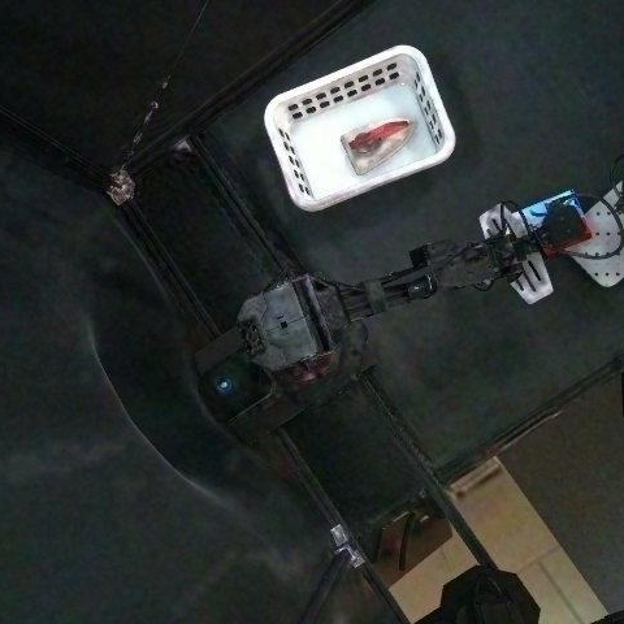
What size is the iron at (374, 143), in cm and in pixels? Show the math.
Actual size ≈ 12.8 cm
Edge pixels: (348, 156), (417, 122)
Size in pixels = √((417 - 348)² + (156 - 122)²) = 77 px
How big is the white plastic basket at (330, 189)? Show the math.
Actual size ≈ 27.5 cm
Edge pixels: (277, 159), (440, 96)
Size in pixels = √((440 - 277)² + (159 - 96)²) = 175 px
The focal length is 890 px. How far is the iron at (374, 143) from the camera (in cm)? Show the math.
Distance = focal length × actual size / size in pixels = 890 × 12.8 / 77 = 147.9 cm
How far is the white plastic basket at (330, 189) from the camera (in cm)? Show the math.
Distance = focal length × actual size / size in pixels = 890 × 27.5 / 175 = 139.9 cm
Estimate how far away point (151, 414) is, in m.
1.316
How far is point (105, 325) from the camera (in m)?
1.244
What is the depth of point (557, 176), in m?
1.464
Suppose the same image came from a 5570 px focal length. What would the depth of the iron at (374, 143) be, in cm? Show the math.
Distance = focal length × actual size / size in pixels = 5570 × 12.8 / 77 = 925.9 cm
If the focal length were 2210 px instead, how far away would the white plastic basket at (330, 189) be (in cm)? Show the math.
Distance = focal length × actual size / size in pixels = 2210 × 27.5 / 175 = 347.3 cm
